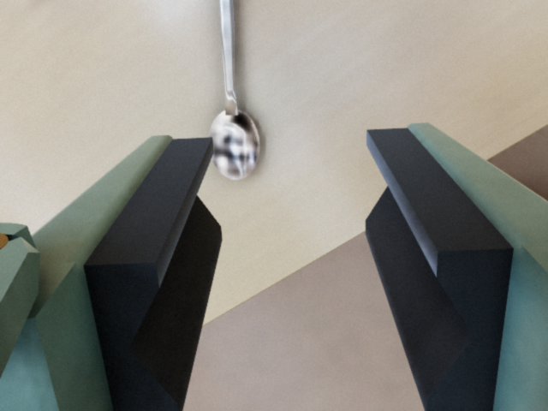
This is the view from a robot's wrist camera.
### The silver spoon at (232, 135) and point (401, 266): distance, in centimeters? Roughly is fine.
22

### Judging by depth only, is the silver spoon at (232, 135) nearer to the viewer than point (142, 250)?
no

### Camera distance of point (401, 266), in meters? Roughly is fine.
0.08

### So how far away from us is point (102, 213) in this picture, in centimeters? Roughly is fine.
7

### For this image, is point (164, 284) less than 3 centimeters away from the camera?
no

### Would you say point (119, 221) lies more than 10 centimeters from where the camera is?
no

